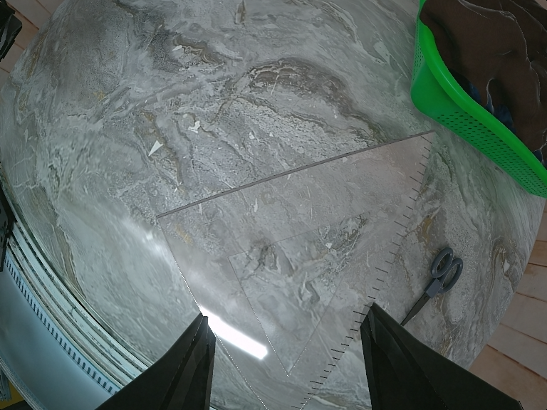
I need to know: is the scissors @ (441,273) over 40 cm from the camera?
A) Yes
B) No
B) No
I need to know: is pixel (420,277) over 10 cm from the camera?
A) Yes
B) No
A) Yes
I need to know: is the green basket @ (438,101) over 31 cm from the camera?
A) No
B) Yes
A) No
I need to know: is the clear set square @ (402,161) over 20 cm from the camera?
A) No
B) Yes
A) No
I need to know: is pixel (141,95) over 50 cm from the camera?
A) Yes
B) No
B) No
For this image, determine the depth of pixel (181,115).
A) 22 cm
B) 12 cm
A) 22 cm
